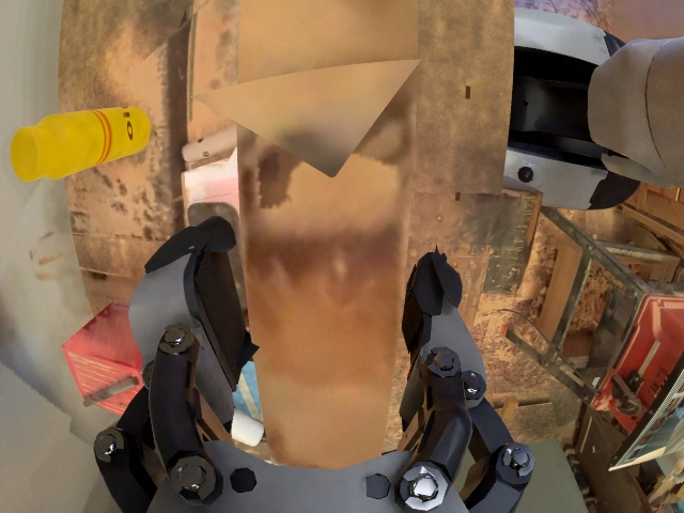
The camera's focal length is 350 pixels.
camera range to the yellow bottle at (114, 129)	0.320 m.
the yellow bottle at (114, 129) left or right of hand	Left.
